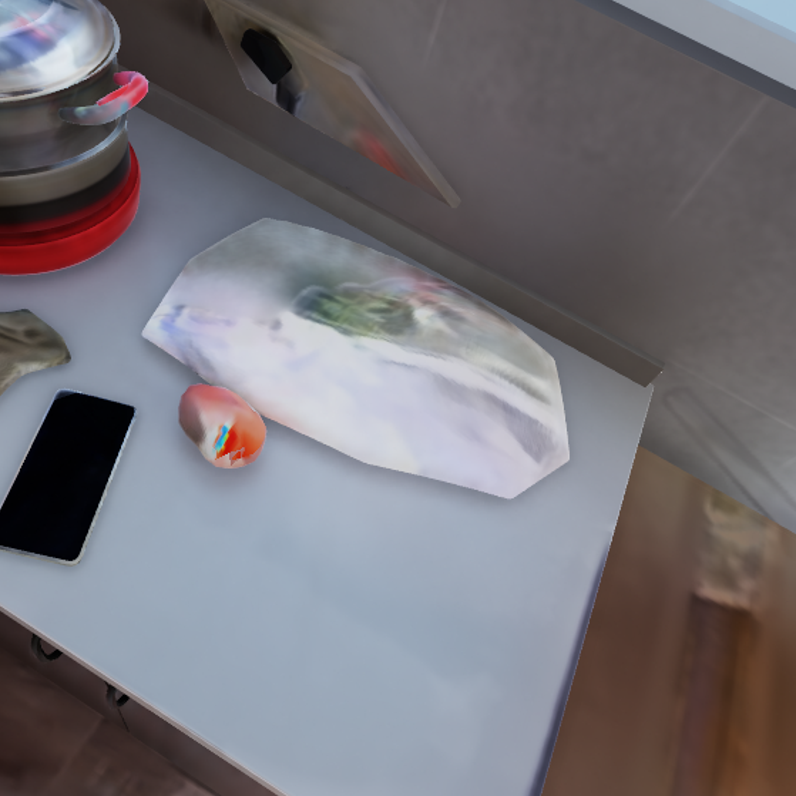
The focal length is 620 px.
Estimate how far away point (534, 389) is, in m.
0.671
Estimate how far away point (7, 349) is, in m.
0.578
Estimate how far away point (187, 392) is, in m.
0.568
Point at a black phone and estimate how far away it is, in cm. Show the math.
Pixel: (77, 422)
Edges: (29, 558), (92, 394)
Size in pixels = √((92 − 29)² + (558 − 394)²) = 176 px
Real size ≈ 15.8 cm
Distance from the camera = focal length × real size / size in pixels = 620 × 15.8 / 176 = 55.7 cm
